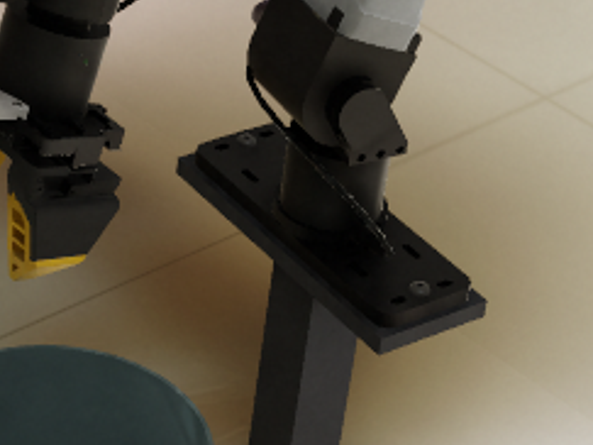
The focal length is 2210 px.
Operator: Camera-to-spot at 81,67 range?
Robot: Around 1149 mm.
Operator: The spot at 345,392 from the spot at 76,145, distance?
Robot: They're about 345 mm apart.
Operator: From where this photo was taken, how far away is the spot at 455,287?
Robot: Estimated at 1299 mm.
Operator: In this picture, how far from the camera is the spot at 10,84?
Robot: Depth: 1149 mm.
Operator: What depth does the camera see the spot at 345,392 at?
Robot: Approximately 1418 mm.
